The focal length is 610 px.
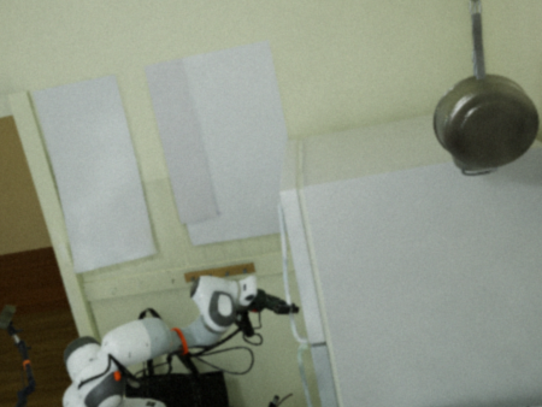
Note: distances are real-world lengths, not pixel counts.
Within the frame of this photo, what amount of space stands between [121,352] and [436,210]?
0.984 meters

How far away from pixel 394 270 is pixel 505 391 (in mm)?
543

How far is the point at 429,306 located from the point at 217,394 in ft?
3.855

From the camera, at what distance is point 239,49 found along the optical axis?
2.449m

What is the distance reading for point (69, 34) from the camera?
96.69 inches

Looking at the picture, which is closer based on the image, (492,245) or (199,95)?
(492,245)

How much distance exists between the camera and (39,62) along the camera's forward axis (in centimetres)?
249.7

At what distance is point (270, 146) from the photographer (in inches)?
101.03

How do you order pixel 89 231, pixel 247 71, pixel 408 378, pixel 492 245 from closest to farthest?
pixel 492 245 → pixel 408 378 → pixel 247 71 → pixel 89 231

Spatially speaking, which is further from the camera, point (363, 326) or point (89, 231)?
point (89, 231)

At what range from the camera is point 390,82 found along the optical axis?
246.8cm

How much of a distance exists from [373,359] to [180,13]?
1.504 metres

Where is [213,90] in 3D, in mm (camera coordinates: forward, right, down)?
(2504, -239, -469)

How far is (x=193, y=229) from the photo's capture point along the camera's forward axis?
2.690 m

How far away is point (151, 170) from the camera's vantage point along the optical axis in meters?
2.625

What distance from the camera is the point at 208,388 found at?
269.1cm

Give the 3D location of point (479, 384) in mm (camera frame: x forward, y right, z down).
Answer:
(2003, 657, 571)
